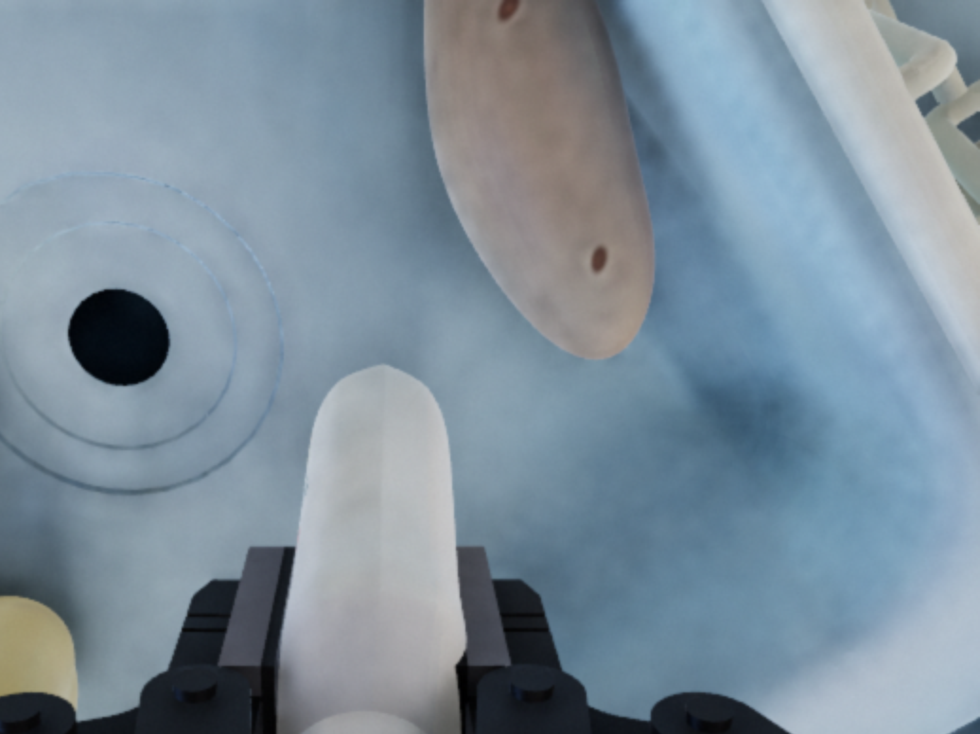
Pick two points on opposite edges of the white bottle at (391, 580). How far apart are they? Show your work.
Real size ≈ 2.1 cm
Edges: (293, 576), (457, 583)
Size in the image = √((457 - 293)² + (583 - 576)²) = 164 px
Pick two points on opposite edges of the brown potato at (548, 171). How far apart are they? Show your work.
Real size ≈ 3.0 cm
Edges: (448, 194), (637, 152)
Size in the image = √((637 - 448)² + (194 - 152)²) = 194 px
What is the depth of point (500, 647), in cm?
15.1
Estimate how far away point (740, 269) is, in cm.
20.6
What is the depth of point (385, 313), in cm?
22.5
